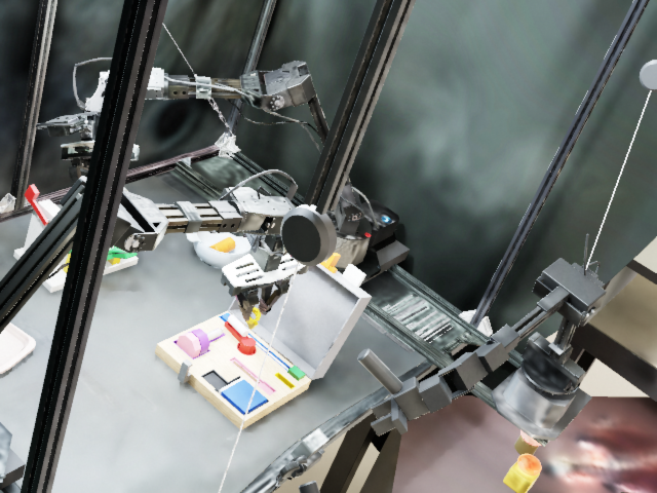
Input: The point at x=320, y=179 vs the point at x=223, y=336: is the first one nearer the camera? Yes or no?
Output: yes
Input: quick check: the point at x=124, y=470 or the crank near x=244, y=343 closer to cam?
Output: point at x=124, y=470
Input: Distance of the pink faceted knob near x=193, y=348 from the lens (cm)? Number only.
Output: 158
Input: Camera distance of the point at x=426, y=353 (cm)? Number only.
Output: 183
